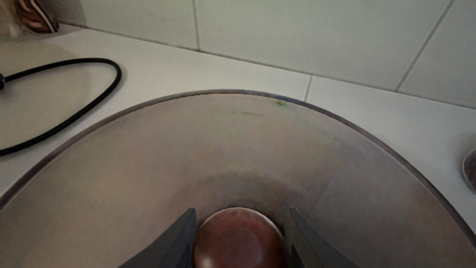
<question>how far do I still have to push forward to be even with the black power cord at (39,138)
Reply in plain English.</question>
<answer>The axial distance from the jaws to the black power cord is 17.9 cm.</answer>
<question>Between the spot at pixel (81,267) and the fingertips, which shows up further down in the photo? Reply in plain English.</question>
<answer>The spot at pixel (81,267) is further down in the photo.</answer>
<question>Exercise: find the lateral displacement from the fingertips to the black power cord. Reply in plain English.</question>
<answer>To be in line with the black power cord, the fingertips should slide 25.0 cm left.</answer>
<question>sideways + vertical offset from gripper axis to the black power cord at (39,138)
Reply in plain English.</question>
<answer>The in-plane displacement from the gripper axis to the black power cord at (39,138) amounts to 25.0 cm left and 5.3 cm down.</answer>
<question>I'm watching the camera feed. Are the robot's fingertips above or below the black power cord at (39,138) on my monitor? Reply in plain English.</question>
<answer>In the image, the robot's fingertips are below the black power cord at (39,138).</answer>
